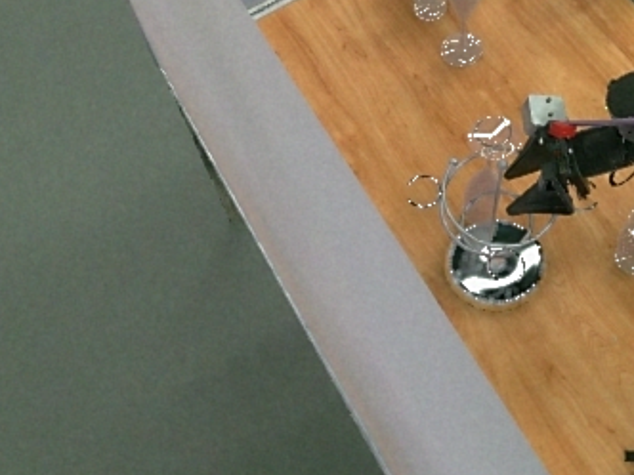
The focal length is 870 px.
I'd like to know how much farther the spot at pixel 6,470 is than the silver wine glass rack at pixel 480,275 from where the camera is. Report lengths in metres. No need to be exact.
0.7 meters
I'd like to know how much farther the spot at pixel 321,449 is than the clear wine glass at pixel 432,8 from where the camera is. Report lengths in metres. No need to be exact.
0.5 meters
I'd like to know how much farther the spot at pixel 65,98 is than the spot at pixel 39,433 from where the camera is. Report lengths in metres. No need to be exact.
0.4 meters
